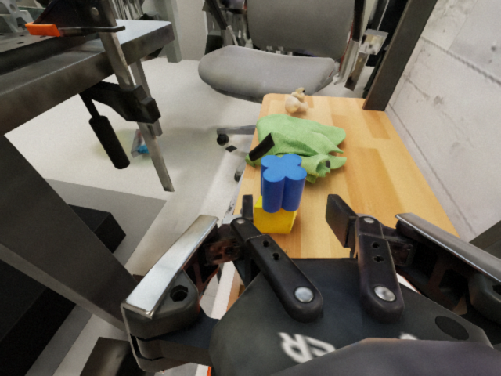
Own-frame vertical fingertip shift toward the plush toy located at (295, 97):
up
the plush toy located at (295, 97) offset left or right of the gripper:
5.6 cm to the right
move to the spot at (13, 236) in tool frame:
28.9 cm to the left; 6.3 cm down; 5.0 cm forward
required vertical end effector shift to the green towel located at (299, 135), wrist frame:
3.1 cm up
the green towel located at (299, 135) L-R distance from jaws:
3.8 cm to the right
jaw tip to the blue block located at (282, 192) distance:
2.0 cm
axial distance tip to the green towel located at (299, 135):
15.2 cm
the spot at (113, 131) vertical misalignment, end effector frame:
3.4 cm up
